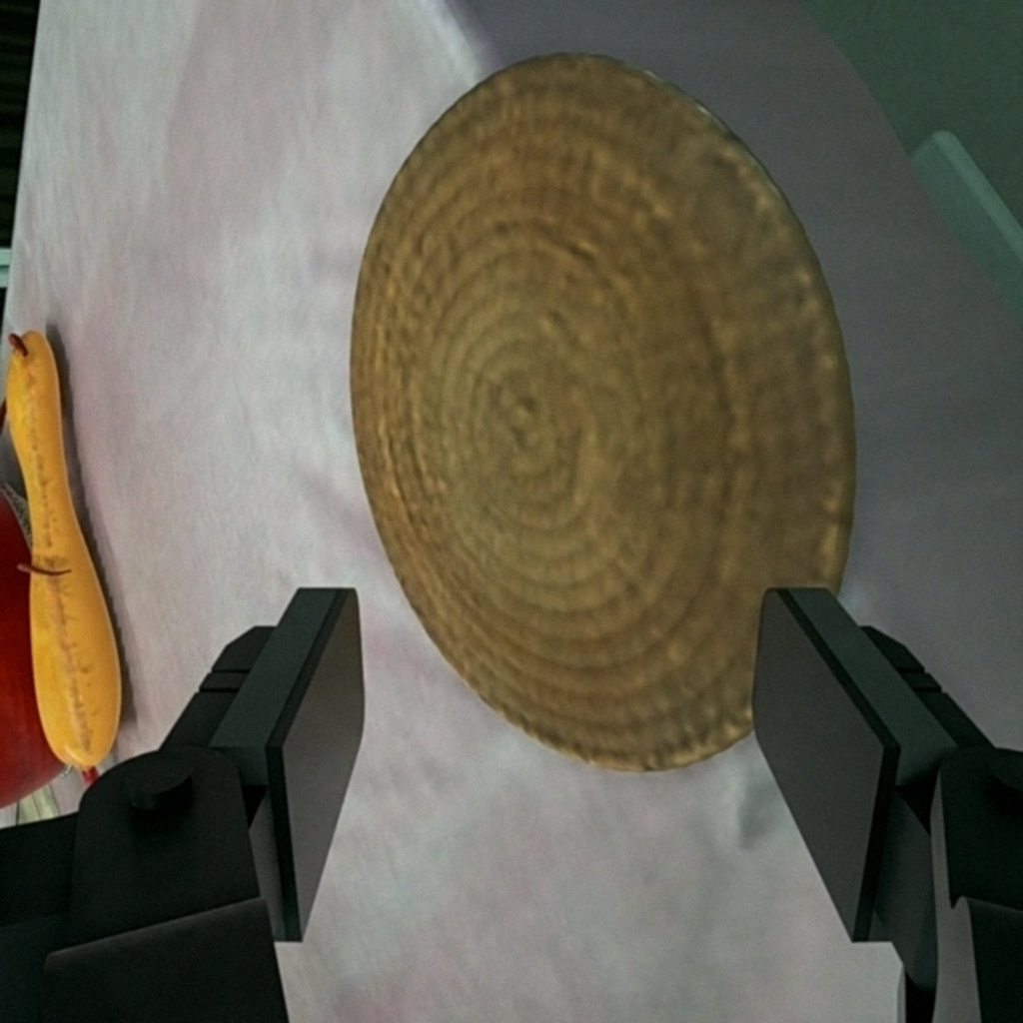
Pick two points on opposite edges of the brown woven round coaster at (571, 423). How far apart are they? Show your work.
Actual span ≈ 14.8 cm
Edges: (535, 56), (671, 769)
Span in pixels = √((671 − 535)² + (769 − 56)²) = 726 px
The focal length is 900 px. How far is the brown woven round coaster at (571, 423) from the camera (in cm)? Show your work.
Depth = focal length × actual span ÷ span in pixels = 900 × 14.8 ÷ 726 = 18.3 cm
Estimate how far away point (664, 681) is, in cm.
18.5
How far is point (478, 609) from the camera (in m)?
0.231
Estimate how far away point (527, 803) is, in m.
0.239
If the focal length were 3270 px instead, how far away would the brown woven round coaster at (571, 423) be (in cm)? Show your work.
Depth = focal length × actual span ÷ span in pixels = 3270 × 14.8 ÷ 726 = 66.7 cm
